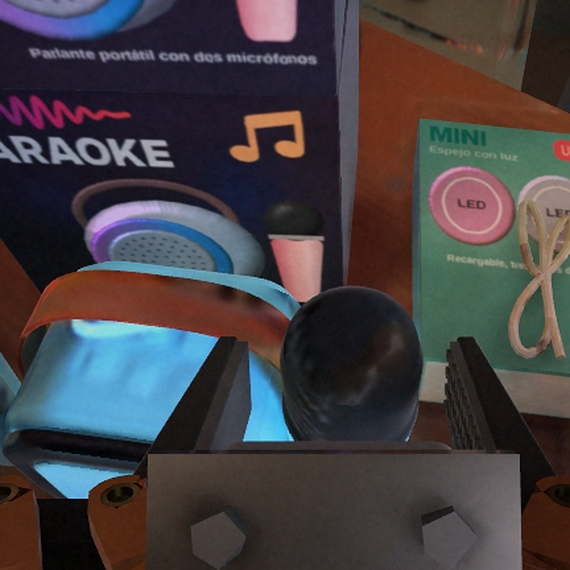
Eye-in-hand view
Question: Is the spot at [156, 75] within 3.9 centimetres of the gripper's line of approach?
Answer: no

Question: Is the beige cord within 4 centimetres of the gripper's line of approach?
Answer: no

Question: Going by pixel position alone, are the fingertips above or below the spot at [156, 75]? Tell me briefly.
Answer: In the image, the fingertips are below the spot at [156, 75].

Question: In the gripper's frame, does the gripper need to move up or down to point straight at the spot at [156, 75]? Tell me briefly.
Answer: It's up.

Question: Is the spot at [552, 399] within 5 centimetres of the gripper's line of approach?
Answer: no

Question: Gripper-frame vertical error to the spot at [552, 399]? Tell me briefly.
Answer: You'd move 5.3 centimetres down.

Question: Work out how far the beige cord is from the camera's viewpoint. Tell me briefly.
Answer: Depth: 27.4 centimetres.

